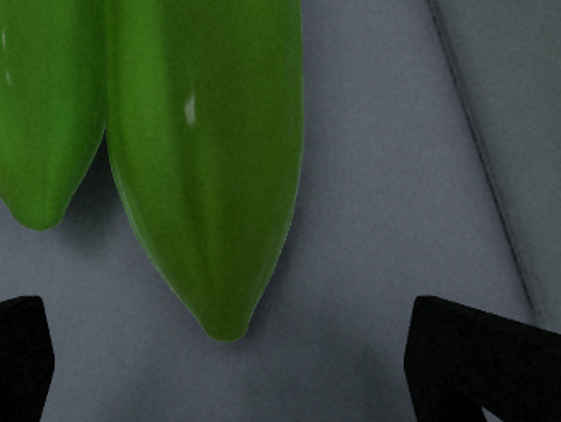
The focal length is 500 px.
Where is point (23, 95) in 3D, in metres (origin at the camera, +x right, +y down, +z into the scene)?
(-0.058, -0.026, 0.111)

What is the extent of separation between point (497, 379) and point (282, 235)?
0.248 feet

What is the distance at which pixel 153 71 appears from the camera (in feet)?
0.364

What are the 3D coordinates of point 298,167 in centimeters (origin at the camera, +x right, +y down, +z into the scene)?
(0.4, -1.0, 12.9)

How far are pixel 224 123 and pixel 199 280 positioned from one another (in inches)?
1.44

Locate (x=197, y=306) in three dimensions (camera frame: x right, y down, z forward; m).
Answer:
(-0.021, 0.024, 0.122)

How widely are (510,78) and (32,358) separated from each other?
0.468 ft

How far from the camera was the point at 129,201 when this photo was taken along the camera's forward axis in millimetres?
117

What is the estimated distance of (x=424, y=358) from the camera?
76 millimetres

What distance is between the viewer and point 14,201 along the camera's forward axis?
11.3 cm

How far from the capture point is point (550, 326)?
160 mm

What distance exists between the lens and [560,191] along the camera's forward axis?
0.469ft

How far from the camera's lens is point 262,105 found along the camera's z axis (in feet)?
0.375

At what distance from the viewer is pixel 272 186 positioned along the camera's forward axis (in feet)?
0.384

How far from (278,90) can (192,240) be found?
4.0 cm

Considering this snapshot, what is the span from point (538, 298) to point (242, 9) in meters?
0.124

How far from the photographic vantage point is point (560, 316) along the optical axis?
0.155 meters

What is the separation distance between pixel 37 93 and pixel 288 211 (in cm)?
6.4
